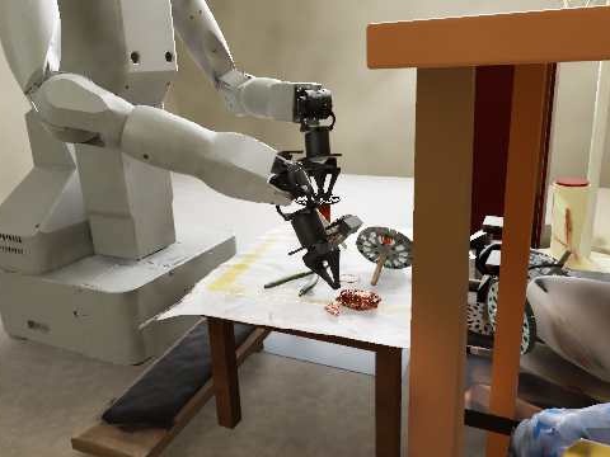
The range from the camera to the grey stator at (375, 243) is 1.1 m.
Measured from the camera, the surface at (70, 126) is 0.9 m away.
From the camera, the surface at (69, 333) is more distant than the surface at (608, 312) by 0.5 m.
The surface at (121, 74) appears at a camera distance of 1.2 m.
